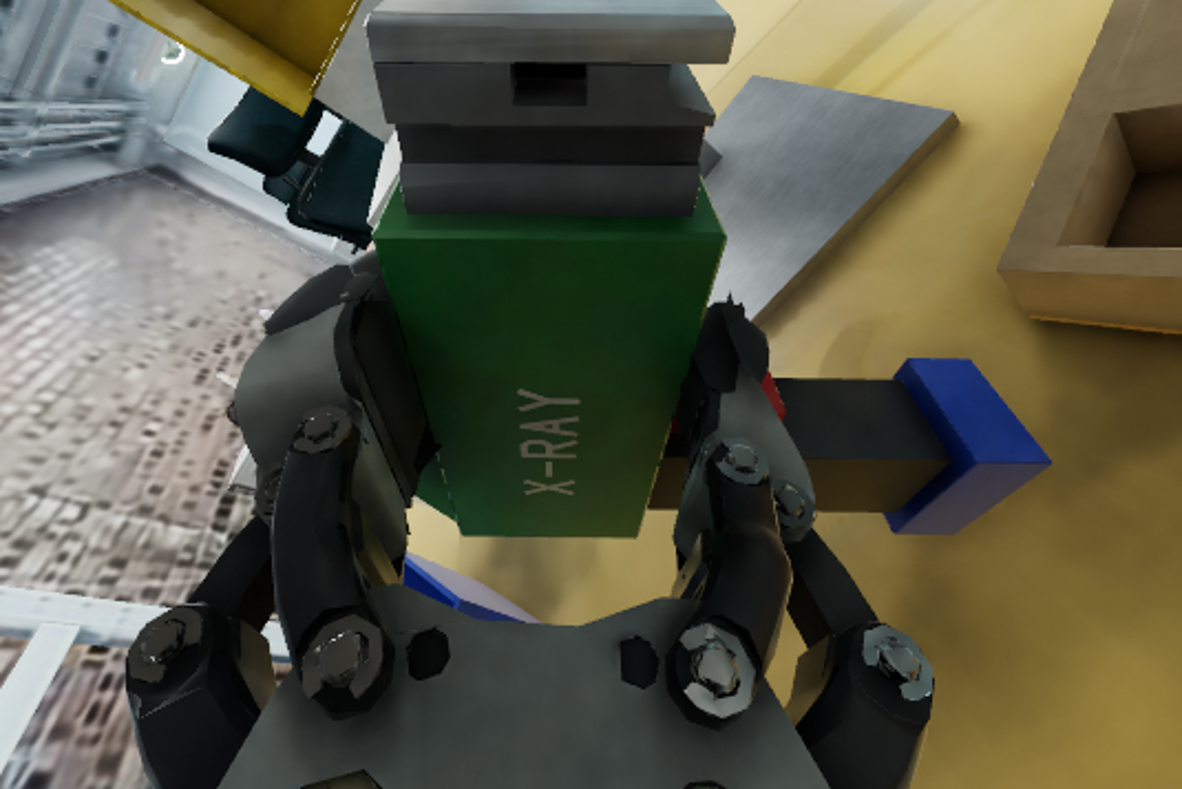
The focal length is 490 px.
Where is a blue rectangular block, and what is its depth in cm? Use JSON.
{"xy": [959, 491], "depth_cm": 14.9}
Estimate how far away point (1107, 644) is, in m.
0.15
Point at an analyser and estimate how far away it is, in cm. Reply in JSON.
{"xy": [544, 237], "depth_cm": 8.3}
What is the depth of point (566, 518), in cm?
15.5
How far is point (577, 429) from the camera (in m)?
0.12
